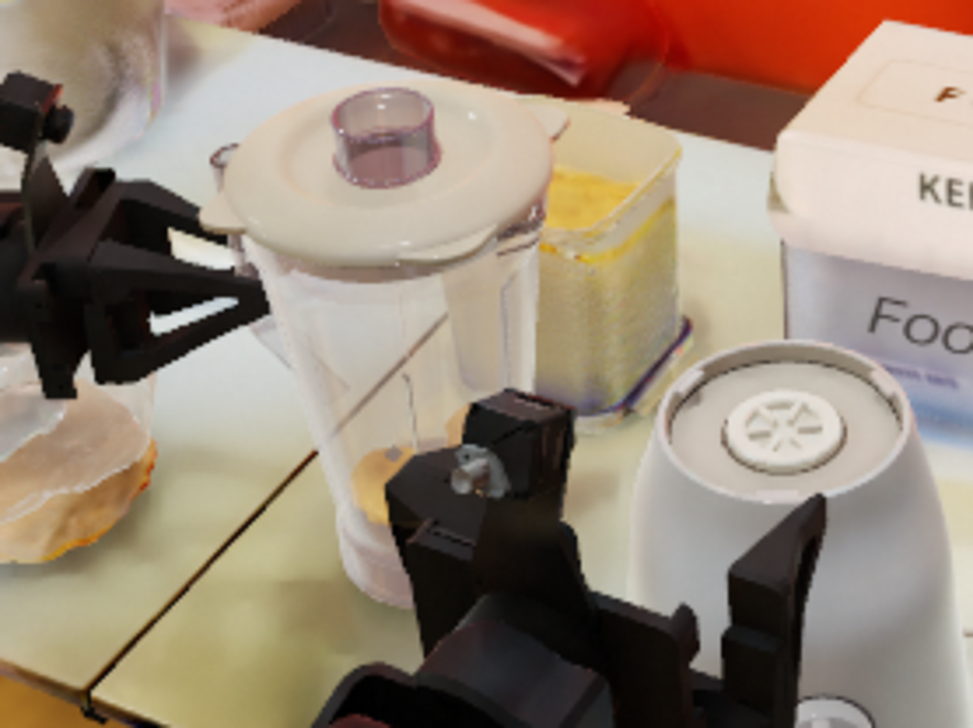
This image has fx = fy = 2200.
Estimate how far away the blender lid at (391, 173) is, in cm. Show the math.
True size ≈ 13.7 cm
Endpoints: (224, 173), (553, 173)
Size in pixels = 553 - 224 = 329 px
Distance = focal length * true size / size in pixels = 2200 * 13.7 / 329 = 91.6 cm
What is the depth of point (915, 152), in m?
1.03
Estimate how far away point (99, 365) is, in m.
0.99
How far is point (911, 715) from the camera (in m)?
0.84
